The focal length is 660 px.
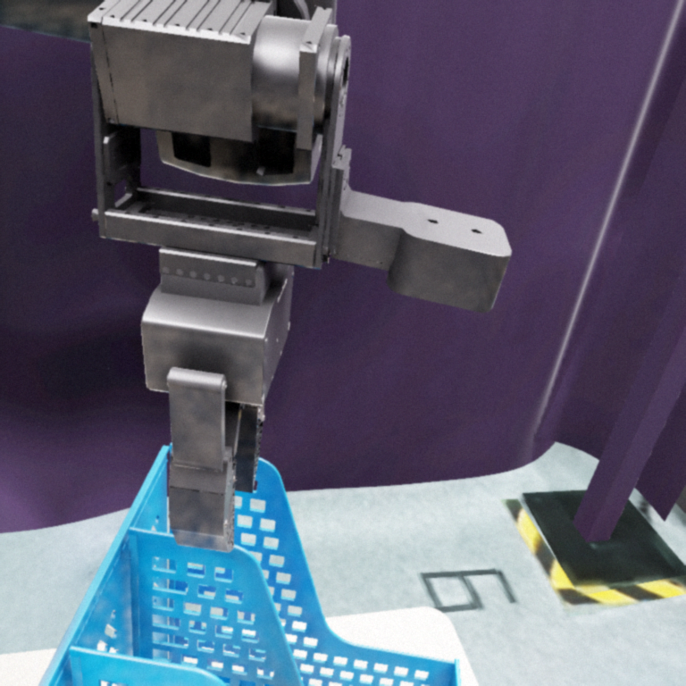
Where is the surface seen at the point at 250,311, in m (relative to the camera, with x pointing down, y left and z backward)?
(-0.014, 0.040, -0.285)

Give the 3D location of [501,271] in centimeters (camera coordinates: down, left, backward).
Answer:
(-3.0, -6.6, -27.3)

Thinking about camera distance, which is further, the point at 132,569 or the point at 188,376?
the point at 132,569

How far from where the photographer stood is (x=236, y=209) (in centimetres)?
30.8

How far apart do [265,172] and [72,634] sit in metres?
0.257

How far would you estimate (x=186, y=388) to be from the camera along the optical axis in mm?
279

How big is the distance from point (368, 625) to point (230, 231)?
0.542m

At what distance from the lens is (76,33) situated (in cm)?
33.5

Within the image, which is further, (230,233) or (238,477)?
(238,477)

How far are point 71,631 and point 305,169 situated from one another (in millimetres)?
265

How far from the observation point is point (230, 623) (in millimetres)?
436

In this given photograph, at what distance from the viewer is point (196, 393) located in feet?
0.922

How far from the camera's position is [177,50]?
0.240 metres

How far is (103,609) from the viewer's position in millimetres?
389

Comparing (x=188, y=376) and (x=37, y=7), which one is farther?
(x=37, y=7)

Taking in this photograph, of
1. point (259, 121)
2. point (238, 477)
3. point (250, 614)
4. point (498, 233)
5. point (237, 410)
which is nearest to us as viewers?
point (259, 121)

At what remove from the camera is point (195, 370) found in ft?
0.951

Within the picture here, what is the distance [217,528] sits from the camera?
0.322 metres

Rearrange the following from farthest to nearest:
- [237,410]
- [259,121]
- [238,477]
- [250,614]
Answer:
[250,614] → [238,477] → [237,410] → [259,121]

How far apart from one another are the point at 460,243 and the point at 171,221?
12.0cm

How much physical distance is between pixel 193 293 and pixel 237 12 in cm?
11.3

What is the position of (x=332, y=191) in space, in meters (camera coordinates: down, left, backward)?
(-0.061, 0.004, -0.264)

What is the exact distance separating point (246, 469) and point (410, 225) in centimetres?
19.2
